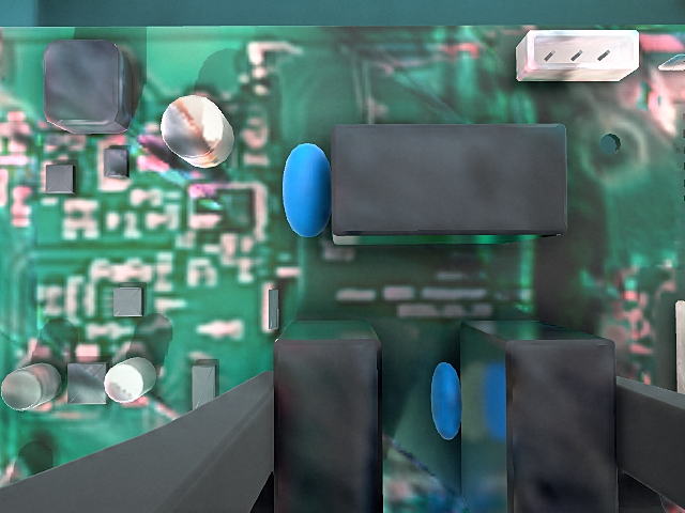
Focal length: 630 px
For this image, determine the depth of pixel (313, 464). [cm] 7.3
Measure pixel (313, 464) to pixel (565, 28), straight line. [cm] 7.9
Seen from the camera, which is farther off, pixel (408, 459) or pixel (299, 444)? pixel (408, 459)
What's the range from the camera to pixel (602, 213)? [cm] 10.2
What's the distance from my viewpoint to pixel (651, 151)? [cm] 10.3
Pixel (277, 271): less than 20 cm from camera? Yes
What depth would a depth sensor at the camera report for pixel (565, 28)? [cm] 10.3
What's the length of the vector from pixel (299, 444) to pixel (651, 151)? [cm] 7.4
